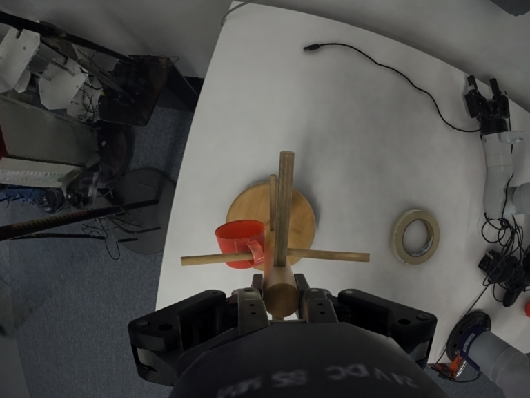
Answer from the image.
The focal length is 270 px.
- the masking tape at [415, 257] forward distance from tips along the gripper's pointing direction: 31.2 centimeters
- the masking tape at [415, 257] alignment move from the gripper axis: 30.7 centimeters to the right, 6.5 centimeters down
